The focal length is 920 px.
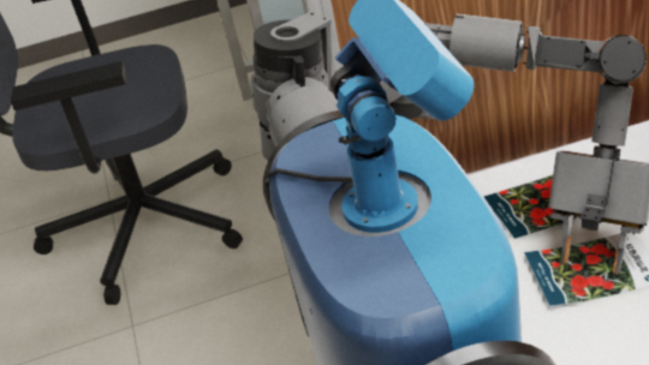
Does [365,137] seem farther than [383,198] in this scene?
No

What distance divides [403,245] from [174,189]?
2246 mm

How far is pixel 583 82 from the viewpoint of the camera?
1598 mm

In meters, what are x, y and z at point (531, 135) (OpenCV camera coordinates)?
(0.370, -0.085, 1.638)

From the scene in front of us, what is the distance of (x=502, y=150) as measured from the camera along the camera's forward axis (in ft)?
5.39

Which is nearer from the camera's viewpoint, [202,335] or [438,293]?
[438,293]

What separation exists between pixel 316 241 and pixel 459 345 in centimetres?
15.4

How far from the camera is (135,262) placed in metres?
2.70

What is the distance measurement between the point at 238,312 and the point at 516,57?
4.456 ft

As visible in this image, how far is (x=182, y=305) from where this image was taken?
252.1 cm

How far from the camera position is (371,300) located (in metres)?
0.72

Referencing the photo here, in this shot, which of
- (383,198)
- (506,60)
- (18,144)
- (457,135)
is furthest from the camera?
(18,144)

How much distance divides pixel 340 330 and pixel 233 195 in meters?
2.16

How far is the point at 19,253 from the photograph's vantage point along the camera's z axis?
2.82 metres

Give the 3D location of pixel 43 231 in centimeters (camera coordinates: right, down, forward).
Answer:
(-82.3, 14.3, 274.1)

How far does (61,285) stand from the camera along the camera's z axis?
267.4 cm

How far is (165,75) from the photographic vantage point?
2.55 meters

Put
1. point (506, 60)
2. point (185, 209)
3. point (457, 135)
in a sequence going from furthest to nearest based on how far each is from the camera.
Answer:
point (185, 209), point (457, 135), point (506, 60)

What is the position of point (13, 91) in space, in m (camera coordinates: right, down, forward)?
(-0.722, -0.211, 2.167)

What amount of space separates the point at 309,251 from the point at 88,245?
213.4 cm

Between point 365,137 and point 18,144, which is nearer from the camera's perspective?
point 365,137

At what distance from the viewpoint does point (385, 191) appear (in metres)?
0.79

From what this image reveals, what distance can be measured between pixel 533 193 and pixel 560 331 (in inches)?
11.65
